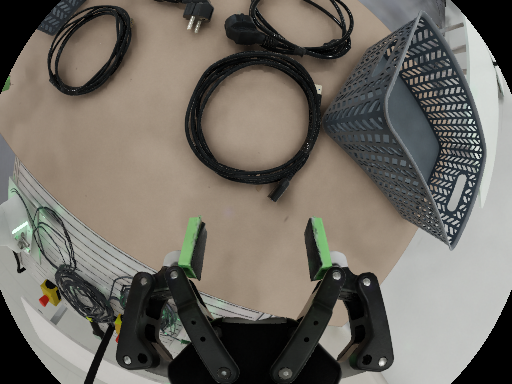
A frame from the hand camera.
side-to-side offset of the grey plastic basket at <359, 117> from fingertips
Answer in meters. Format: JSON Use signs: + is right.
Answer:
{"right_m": 0.096}
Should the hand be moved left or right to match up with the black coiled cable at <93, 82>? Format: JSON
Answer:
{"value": "left"}
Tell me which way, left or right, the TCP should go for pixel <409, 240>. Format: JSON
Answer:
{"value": "right"}
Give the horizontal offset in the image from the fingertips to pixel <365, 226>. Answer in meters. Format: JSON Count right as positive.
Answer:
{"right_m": 0.190}
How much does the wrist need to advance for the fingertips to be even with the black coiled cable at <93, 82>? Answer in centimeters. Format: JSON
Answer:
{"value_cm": 13.1}
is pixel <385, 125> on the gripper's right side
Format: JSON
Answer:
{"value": true}
